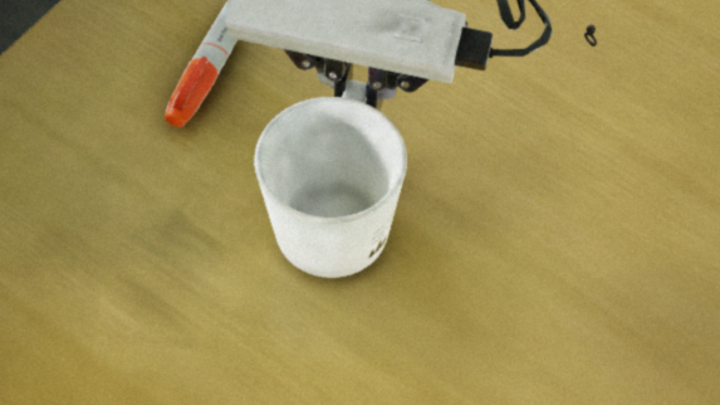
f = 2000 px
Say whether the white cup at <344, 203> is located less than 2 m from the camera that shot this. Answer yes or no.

Yes

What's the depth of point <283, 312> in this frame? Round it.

~1.3 m

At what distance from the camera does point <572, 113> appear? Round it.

~1.4 m

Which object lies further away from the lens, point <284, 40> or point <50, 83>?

Point <50, 83>

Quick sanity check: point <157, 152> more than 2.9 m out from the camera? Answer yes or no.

No

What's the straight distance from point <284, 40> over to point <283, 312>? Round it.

~0.2 m

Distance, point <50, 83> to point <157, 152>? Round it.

~0.1 m

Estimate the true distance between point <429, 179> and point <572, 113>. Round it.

~0.1 m

